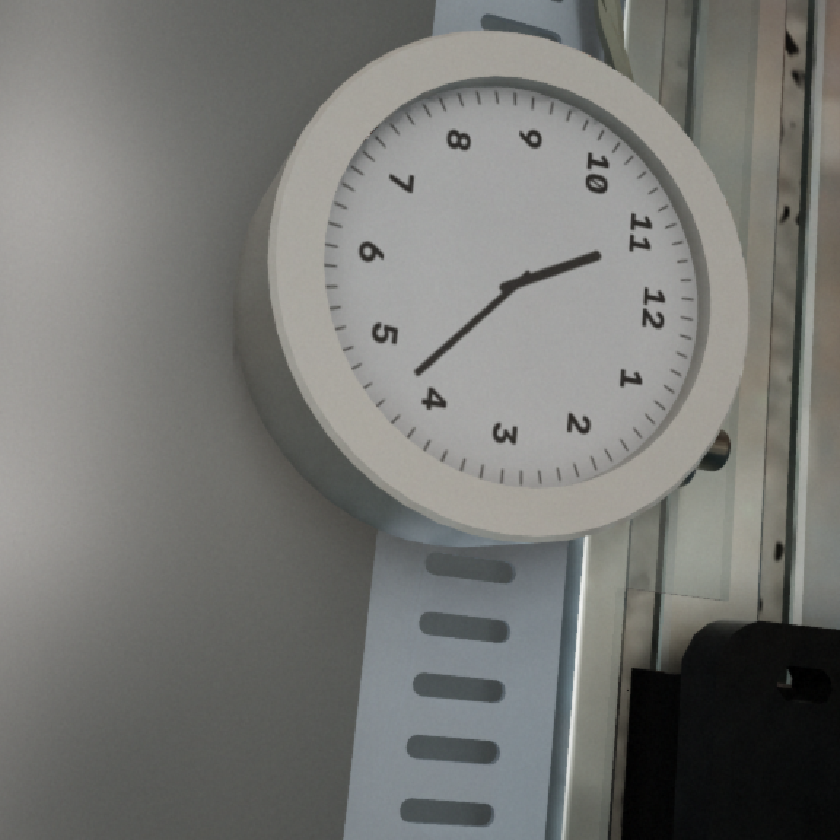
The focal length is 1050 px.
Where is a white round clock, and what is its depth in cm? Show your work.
Pixel: (445, 321)
Edge pixels: (491, 30), (491, 545)
Apparent span = 545 - 30 = 515 px
True span: about 8.3 cm
Distance = focal length * true span / apparent span = 1050 * 8.3 / 515 = 16.9 cm
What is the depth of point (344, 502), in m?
0.179
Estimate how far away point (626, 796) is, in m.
0.200
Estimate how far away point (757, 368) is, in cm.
21.9
